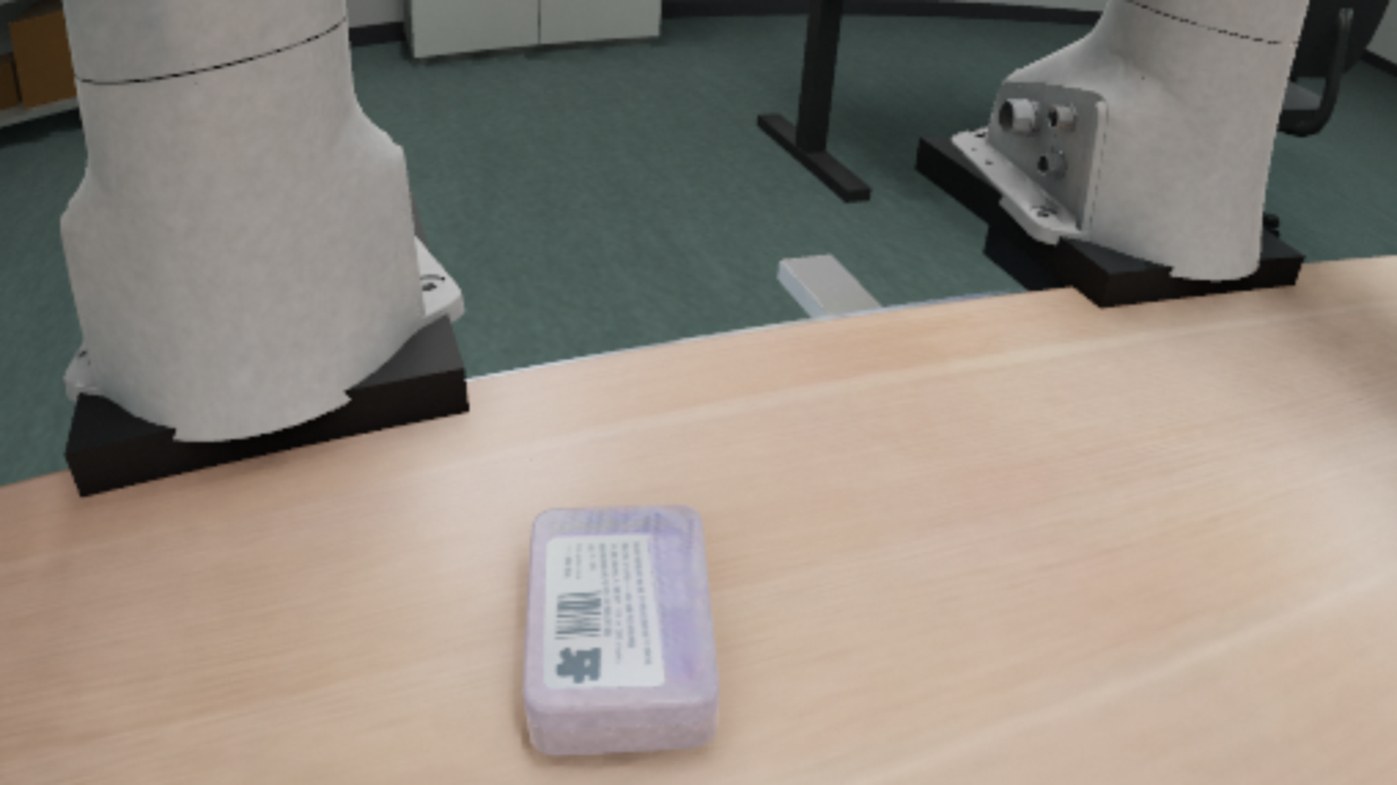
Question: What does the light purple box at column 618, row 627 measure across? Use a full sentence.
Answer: The real-world width of the light purple box at column 618, row 627 is close to 2.2 in.

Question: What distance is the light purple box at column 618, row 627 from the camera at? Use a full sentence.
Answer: The range from the camera to the light purple box at column 618, row 627 is 11.6 in.

